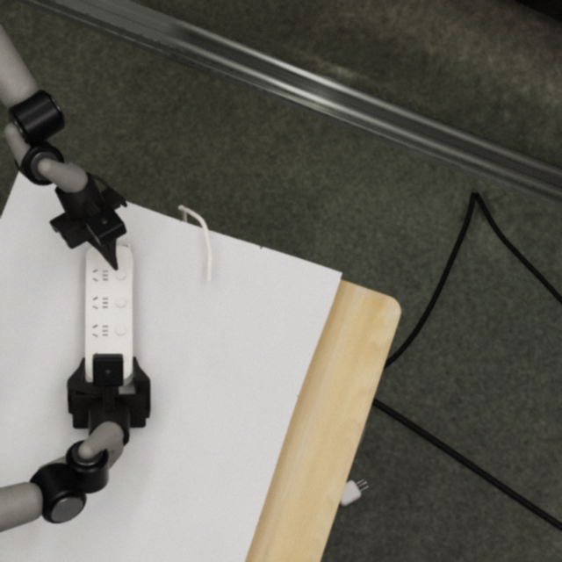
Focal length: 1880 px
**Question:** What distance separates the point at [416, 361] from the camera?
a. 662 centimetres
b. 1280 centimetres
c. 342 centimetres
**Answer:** c. 342 centimetres

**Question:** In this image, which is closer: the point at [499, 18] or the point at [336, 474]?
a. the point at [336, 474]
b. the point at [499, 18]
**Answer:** a. the point at [336, 474]

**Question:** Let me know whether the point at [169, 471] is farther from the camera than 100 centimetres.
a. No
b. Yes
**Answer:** b. Yes

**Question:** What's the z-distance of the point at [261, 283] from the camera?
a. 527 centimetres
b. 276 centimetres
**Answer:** b. 276 centimetres

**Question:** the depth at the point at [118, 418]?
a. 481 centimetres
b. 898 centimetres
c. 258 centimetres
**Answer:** c. 258 centimetres

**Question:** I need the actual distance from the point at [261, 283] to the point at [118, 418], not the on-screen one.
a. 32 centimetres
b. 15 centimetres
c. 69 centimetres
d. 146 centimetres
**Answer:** a. 32 centimetres

